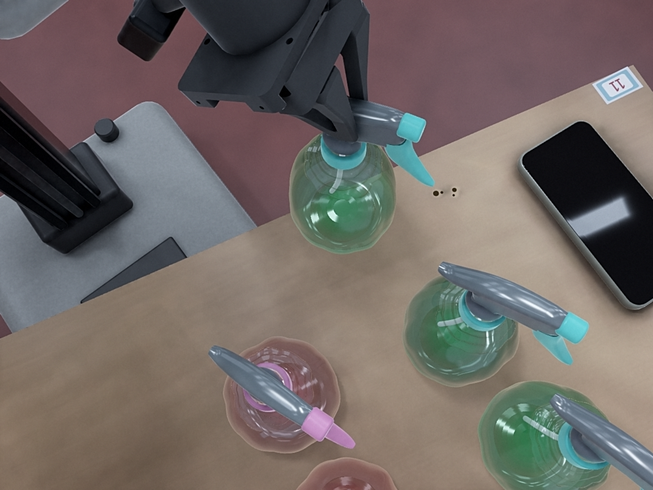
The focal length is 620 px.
How far away from the viewer does pixel (445, 37) sit (cm)? Number only. -> 147.0
Let me know the depth of pixel (604, 169). [cm] Number only. -> 54.9
What depth does the camera see the black smartphone at (615, 221) at (cm)? Number only. -> 53.5
